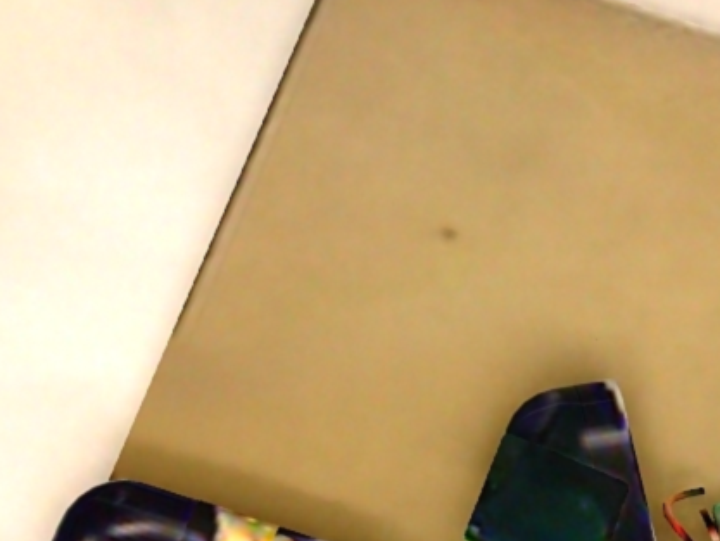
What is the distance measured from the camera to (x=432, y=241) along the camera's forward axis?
301 mm

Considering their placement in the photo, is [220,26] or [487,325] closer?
[487,325]

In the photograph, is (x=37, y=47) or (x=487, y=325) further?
(x=37, y=47)

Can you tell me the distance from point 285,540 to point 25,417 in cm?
9.6

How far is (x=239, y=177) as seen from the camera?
31.0cm

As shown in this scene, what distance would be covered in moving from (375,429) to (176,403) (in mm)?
64

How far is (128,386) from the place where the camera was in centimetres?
29.8

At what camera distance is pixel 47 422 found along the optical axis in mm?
296

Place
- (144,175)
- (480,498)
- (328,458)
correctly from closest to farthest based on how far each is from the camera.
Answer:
1. (480,498)
2. (328,458)
3. (144,175)

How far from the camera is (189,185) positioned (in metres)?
0.315

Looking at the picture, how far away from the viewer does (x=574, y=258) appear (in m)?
0.296

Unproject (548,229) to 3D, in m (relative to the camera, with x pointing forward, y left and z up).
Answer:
(0.299, -0.062, 0.014)

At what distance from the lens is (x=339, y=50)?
32.1 centimetres

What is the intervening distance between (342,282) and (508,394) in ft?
0.212

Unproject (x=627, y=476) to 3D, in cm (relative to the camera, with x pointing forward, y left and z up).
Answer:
(26.3, -7.8, -6.0)

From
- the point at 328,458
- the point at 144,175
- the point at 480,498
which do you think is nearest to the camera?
the point at 480,498

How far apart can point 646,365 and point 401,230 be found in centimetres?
9.0

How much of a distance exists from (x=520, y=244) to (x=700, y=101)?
0.081m

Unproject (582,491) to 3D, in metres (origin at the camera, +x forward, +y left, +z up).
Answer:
(0.261, -0.065, -0.064)

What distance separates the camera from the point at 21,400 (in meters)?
0.298

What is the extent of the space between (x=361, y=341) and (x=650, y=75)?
0.136m

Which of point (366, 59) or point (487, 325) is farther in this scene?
point (366, 59)

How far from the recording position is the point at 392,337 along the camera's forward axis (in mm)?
293
